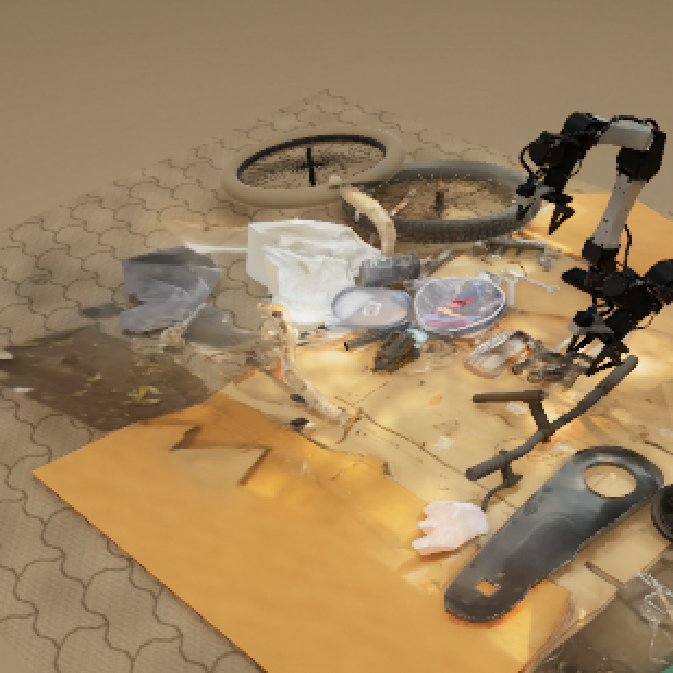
- the dark grey chain guard at [508, 556] depth value (feet): 6.7
- farther one between the bicycle wheel at [445, 168] and the orange cardboard sheet at [356, 615]: bicycle wheel
- viewer distance to pixel [197, 480] (feet): 7.3
- point-to-point distance the orange cardboard sheet at [356, 615]–pixel [323, 358] (feet): 2.9
